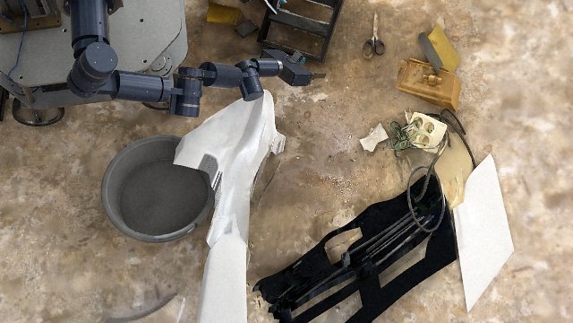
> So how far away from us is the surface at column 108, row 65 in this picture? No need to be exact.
Depth: 3.8m.
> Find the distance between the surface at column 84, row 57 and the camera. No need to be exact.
Approximately 3.8m.
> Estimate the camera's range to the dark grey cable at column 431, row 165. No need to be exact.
Close to 4.3m.
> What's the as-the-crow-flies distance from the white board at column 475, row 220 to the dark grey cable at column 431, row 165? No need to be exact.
About 0.2m.
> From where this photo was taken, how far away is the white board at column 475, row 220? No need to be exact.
Close to 4.3m.
